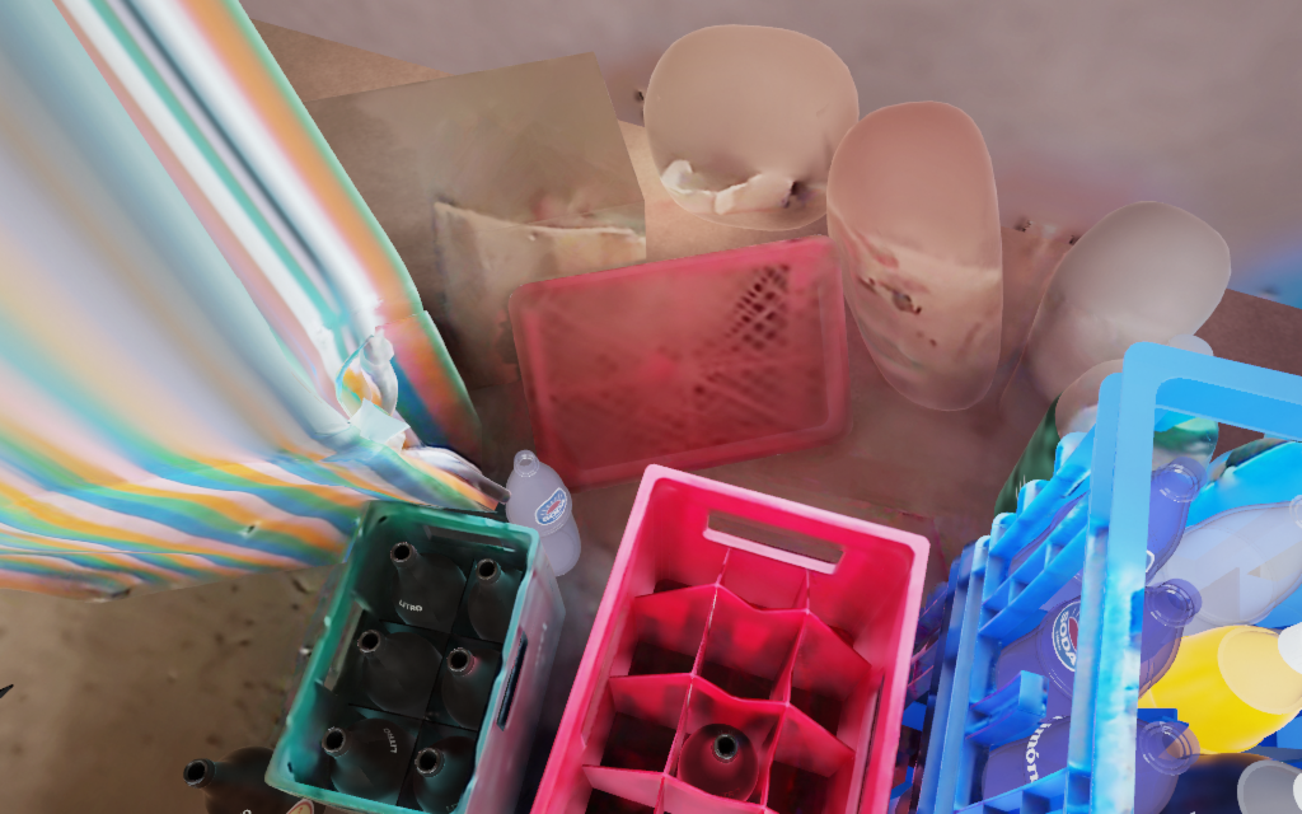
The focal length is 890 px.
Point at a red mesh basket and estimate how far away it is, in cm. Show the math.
Position in the image: (663, 333)
Opposite edges: (524, 392), (846, 338)
Size in pixels = sqrt((846 - 524)^2 + (392 - 338)^2) = 326 px
Physical size ≈ 48.3 cm
Depth = focal length * physical size / size in pixels = 890 * 48.3 / 326 = 131.9 cm
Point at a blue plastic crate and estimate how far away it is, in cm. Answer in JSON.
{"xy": [1116, 555], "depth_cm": 53.8}
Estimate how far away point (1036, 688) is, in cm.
65.7
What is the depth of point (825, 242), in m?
1.292
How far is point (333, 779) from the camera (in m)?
0.987
